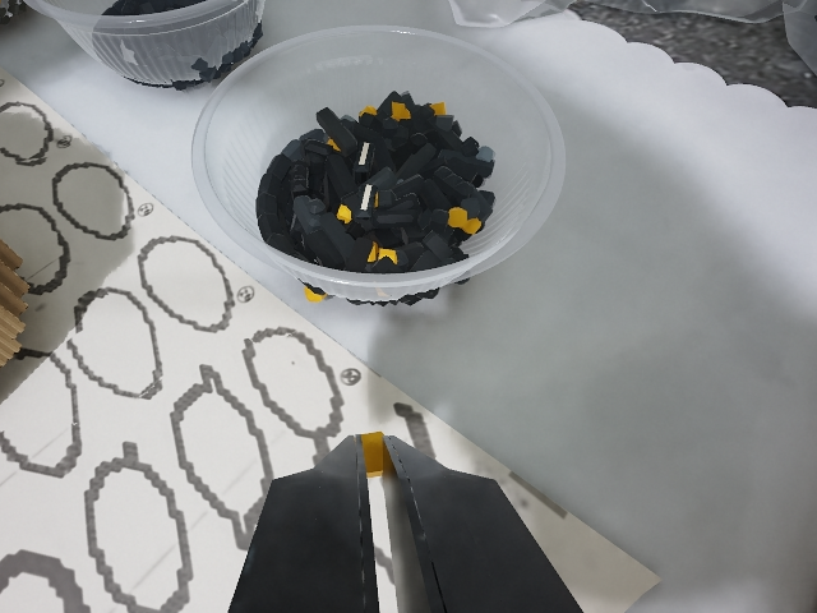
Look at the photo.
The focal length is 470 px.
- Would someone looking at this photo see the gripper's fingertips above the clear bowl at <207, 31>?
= no
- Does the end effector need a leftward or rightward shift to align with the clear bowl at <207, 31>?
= left
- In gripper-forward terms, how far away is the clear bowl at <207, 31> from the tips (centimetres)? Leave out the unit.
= 17.1
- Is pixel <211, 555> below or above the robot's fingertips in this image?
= below
